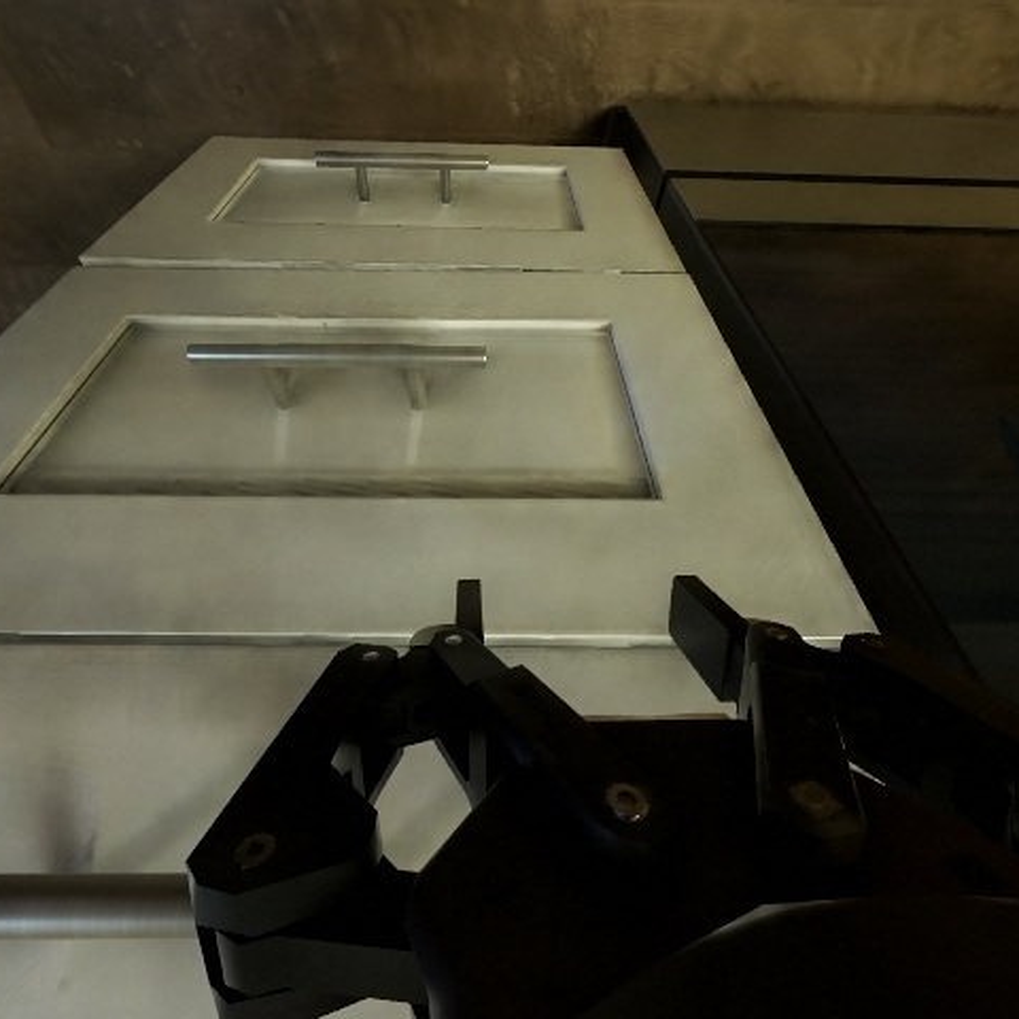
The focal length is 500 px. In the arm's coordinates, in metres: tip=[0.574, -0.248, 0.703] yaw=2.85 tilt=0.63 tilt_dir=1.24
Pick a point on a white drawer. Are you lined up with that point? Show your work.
White drawer: at (519, 219)
Going straight down, the gripper lands at: (512, 85)
Gap right in the picture ~ 0.000 m
Gap up in the picture ~ -0.038 m
Picture right, in the arm's axes = (cos(yaw), sin(yaw)) = (cos(2.85), sin(2.85)) = (-0.958, 0.287)
Picture up, in the arm's axes = (-sin(yaw), cos(yaw)) = (-0.287, -0.958)
Move = gap right * picture right + gap up * picture up = 0.000 * (-0.958, 0.287) + (-0.038) * (-0.287, -0.958) = (0.011, 0.036) m
Target = tip + move = (0.574, -0.248) + (0.011, 0.036) = (0.585, -0.212) m
Length of the move = sqrt(0.011**2 + 0.036**2) = 0.038 m
Lined up (within 0.02 m)? 0.038 >= 0.02, so no
